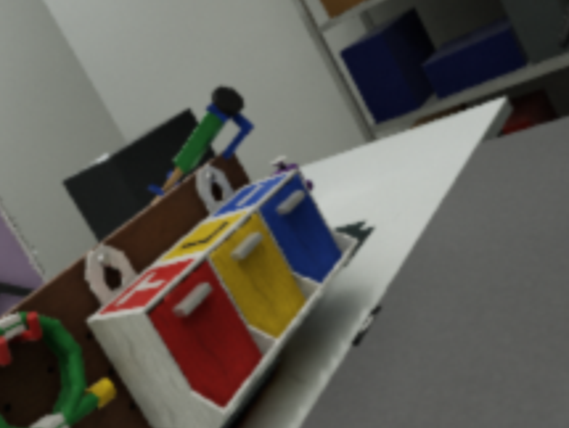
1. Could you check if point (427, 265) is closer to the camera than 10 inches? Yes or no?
no
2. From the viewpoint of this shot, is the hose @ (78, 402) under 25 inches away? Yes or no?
yes
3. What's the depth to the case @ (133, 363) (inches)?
17.8
